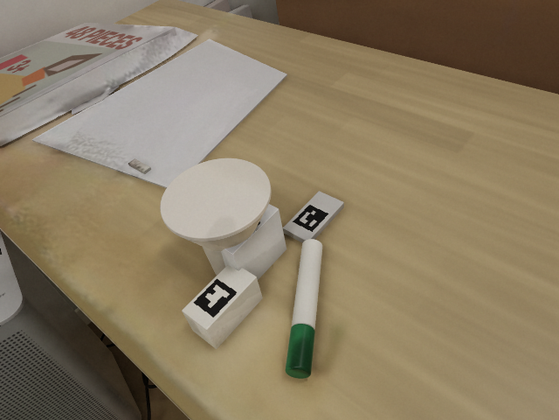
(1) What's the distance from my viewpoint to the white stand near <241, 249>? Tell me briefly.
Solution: Roughly 0.371 m from the viewpoint.
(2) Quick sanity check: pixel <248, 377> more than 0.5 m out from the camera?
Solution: no
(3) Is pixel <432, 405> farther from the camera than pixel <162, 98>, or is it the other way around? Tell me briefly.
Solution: Probably pixel <162, 98>.
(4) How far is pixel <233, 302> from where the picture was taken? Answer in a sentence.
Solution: I'd estimate 0.362 m.
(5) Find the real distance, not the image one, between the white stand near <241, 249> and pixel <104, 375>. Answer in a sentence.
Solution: I get 0.647 m.
